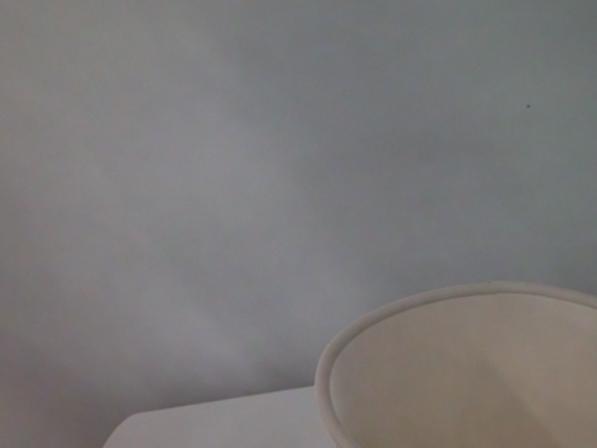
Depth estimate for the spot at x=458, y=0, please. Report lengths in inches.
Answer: 16.9 inches
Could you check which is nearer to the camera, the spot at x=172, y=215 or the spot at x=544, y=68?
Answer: The spot at x=544, y=68
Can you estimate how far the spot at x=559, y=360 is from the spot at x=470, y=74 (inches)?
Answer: 11.5 inches
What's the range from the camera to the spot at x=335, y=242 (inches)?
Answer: 23.6 inches
